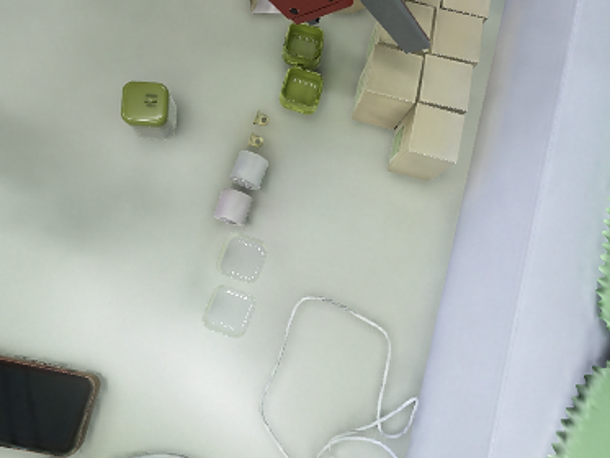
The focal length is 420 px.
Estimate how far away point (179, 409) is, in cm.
40.0
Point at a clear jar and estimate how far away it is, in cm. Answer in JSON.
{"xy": [233, 311], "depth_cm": 41.6}
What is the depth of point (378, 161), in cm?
45.6
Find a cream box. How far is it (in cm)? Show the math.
Location: (380, 102)
Edges: (378, 125), (397, 49)
Size in the image = √((397 − 378)² + (125 − 49)²) = 78 px
Physical size ≈ 8.1 cm
Distance = focal length × physical size / size in the image = 420 × 8.1 / 78 = 43.6 cm
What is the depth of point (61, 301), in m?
0.401
